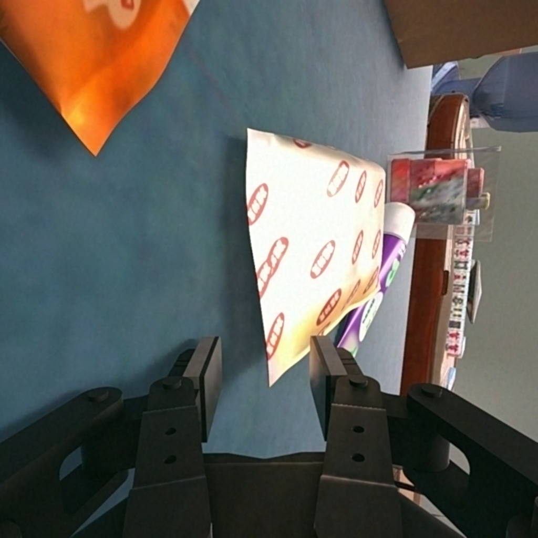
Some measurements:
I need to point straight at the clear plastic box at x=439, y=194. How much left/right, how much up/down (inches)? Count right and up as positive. [6.6, 2.4]
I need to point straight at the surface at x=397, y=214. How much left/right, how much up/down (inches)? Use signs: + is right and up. [4.6, 1.8]
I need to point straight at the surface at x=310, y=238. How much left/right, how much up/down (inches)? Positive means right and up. [0.8, 1.7]
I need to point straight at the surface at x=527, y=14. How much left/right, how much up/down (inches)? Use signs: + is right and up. [8.6, 8.3]
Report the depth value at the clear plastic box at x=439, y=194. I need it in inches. 15.1
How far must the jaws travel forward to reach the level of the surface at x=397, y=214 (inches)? 8.2
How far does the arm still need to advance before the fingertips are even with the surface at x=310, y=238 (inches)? 1.7
